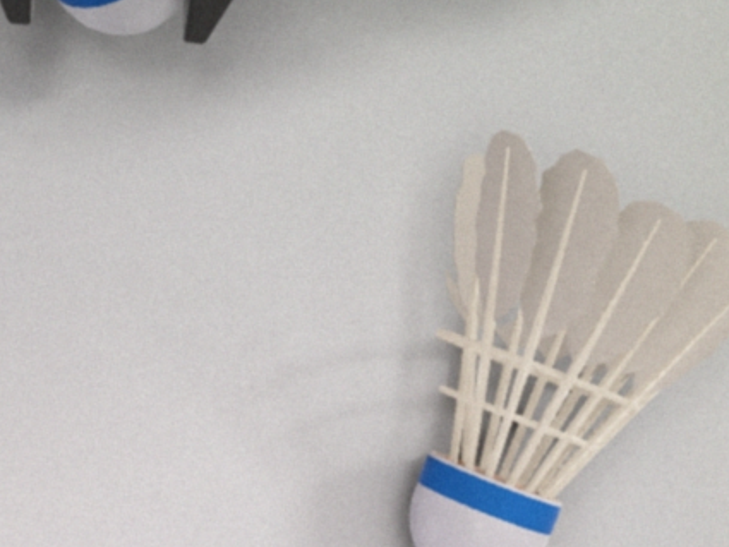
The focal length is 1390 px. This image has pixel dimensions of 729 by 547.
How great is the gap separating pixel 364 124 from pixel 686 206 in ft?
0.239

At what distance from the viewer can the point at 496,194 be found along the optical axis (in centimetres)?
24.3

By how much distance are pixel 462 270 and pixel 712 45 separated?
0.285 feet

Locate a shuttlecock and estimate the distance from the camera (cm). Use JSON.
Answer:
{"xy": [565, 264], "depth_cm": 23.8}

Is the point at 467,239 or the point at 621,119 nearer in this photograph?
the point at 467,239

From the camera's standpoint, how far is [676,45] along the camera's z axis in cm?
31.2

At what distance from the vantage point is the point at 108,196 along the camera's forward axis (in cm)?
27.5

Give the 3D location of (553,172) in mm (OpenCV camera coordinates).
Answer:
(32, -17, 237)

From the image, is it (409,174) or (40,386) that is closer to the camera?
(40,386)

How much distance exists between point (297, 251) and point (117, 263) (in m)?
0.036

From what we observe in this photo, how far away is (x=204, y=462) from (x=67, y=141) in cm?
6.9

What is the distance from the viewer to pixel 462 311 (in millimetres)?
286

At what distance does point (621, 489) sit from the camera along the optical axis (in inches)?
11.27

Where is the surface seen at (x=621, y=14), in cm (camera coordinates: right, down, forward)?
(5.7, -5.8, 31.1)

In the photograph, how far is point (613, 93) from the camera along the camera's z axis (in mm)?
306

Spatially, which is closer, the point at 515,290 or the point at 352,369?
the point at 515,290

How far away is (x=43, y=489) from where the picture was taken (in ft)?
0.853

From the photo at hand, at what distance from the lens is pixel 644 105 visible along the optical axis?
307 mm
